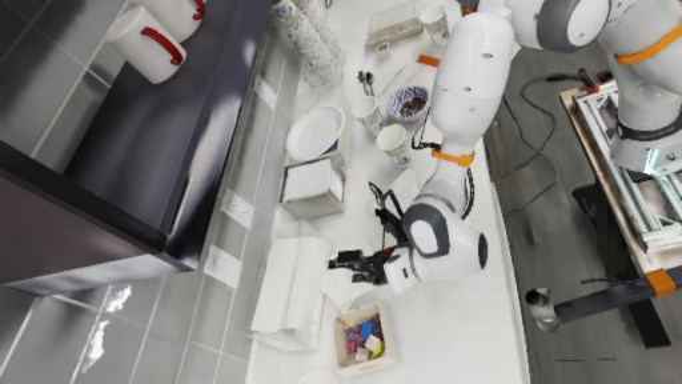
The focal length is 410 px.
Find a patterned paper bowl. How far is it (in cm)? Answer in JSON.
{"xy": [394, 114], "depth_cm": 133.2}
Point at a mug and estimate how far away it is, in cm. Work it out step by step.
Location: (136, 31)
Edges: (130, 62), (163, 28)
Span in pixels = √((163 - 130)² + (62 - 28)²) = 47 px
Actual span ≈ 7.8 cm
Depth = focal length · actual span / span in pixels = 410 · 7.8 / 47 = 68.0 cm
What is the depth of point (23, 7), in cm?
69.1
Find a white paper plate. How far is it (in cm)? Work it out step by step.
Location: (321, 130)
Edges: (290, 157), (339, 108)
Span in pixels = √((339 - 290)² + (157 - 108)²) = 69 px
Actual span ≈ 22.4 cm
Depth = focal length · actual span / span in pixels = 410 · 22.4 / 69 = 133.1 cm
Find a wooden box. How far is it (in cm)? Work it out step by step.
Location: (356, 315)
Edges: (355, 308), (368, 371)
Span in pixels = √((368 - 355)² + (371 - 308)²) = 64 px
Actual span ≈ 14.4 cm
Depth = focal length · actual span / span in pixels = 410 · 14.4 / 64 = 92.2 cm
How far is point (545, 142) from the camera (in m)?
2.021
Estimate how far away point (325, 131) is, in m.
1.323
